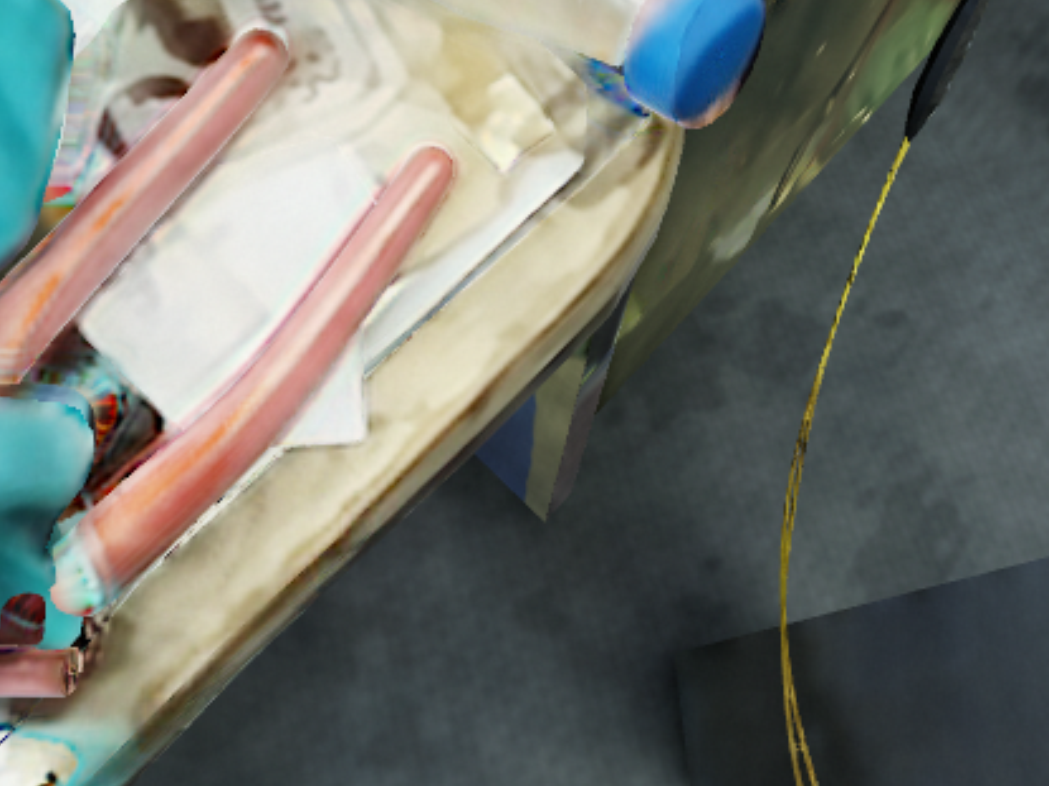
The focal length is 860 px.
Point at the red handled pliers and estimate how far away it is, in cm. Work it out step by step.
Position in the image: (127, 539)
Edge pixels: (61, 608), (454, 172)
Size in pixels = sqrt((454 - 61)^2 + (608 - 172)^2) = 587 px
Real size ≈ 11.3 cm
Distance = focal length * real size / size in pixels = 860 * 11.3 / 587 = 16.6 cm
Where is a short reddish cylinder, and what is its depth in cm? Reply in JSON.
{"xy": [44, 665], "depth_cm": 14.8}
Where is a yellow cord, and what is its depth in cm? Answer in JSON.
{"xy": [954, 39], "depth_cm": 48.7}
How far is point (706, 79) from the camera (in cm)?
17.2
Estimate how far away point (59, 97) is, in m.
0.16
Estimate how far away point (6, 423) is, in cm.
14.7
